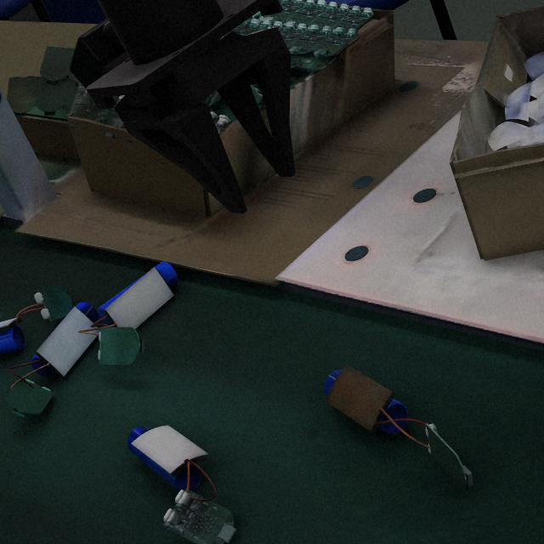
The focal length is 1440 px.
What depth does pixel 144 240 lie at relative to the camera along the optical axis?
118.2 cm

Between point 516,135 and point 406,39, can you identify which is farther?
point 406,39

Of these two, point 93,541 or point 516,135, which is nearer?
point 93,541

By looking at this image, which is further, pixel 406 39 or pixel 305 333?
pixel 406 39

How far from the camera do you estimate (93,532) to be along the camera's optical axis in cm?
90.6

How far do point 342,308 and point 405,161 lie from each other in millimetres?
167

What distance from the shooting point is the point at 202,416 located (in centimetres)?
96.6

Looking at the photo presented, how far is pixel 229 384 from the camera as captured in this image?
98.5 cm

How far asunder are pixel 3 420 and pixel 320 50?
1.275 feet

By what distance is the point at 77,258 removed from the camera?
4.031ft

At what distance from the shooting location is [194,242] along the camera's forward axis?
114.6cm

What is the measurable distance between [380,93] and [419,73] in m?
0.038

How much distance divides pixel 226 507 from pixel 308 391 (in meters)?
0.107

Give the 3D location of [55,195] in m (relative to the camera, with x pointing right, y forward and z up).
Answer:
(-0.197, 1.317, 0.070)

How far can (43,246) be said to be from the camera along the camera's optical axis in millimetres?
1273

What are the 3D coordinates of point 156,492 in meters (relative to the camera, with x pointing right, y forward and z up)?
(-0.073, 0.915, -0.140)

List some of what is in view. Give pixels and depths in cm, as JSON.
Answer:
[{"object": "white backing paper", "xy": [133, 302], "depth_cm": 109.1}, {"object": "brown cardboard sheet", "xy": [274, 229], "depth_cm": 111.5}]

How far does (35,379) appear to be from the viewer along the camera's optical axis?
3.571ft
